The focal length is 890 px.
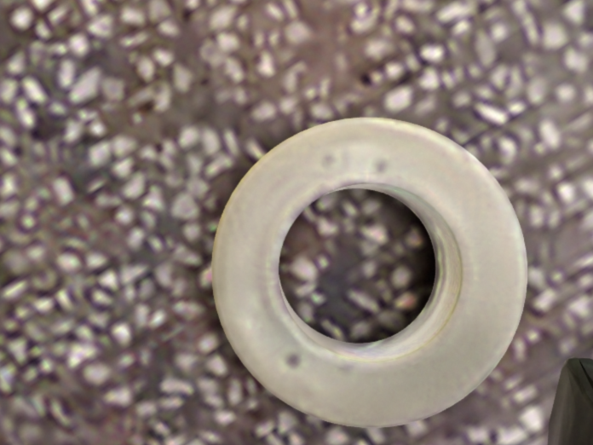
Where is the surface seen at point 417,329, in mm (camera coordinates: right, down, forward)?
(18, 16, 130)

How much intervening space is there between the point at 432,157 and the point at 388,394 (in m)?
0.032

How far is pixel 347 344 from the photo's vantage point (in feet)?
0.437

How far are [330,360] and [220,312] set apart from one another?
0.016m

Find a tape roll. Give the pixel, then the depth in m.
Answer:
(417, 171), 0.119 m

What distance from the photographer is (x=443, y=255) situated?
0.426 feet

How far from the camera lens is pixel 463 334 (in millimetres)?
119

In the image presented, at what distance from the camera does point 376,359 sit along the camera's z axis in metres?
0.121

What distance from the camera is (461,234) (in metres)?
0.119

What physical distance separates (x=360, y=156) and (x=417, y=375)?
0.030 metres

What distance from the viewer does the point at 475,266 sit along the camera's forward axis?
11.9cm

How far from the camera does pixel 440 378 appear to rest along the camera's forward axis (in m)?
0.119

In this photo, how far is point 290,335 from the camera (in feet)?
0.388

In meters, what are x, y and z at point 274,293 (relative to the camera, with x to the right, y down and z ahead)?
(-0.003, 0.009, 0.118)
